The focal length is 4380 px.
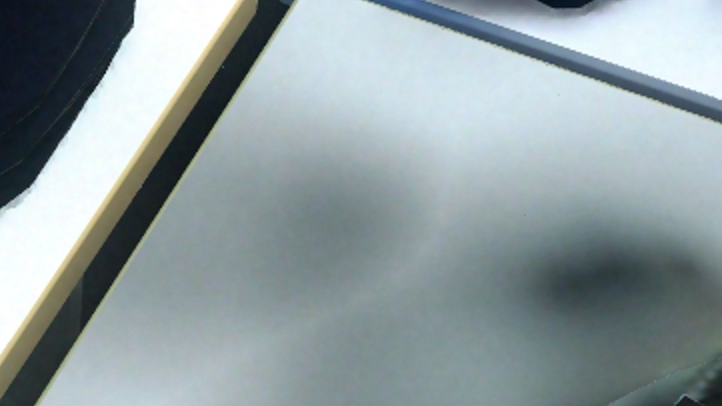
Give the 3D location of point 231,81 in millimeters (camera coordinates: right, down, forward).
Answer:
(-120, -112, 4036)

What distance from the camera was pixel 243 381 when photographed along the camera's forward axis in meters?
2.767

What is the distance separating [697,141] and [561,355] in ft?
0.736

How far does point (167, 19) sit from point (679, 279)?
0.405m

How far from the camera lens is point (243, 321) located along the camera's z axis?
9.195 feet

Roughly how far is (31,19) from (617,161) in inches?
16.05

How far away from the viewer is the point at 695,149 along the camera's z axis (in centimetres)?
294.5

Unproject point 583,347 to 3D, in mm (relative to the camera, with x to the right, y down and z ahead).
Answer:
(142, 92, 2811)

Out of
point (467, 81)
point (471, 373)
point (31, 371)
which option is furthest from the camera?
point (31, 371)

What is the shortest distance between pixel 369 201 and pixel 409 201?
0.027 meters

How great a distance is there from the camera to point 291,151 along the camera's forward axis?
2.912m

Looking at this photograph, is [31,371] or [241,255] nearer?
[241,255]

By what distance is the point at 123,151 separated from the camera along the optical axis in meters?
2.902

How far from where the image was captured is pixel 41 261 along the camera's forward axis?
282.7 centimetres

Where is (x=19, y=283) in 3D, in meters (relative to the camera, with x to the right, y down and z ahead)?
(-0.219, 0.051, 2.812)

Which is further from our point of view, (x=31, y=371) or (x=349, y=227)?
(x=31, y=371)

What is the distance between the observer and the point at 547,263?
2860mm

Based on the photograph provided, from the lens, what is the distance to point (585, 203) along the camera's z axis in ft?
9.519

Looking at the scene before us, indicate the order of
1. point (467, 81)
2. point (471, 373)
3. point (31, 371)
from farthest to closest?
point (31, 371)
point (467, 81)
point (471, 373)

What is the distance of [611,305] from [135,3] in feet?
1.246

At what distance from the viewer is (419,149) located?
2.924 m

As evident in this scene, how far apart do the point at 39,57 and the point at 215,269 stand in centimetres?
17.8
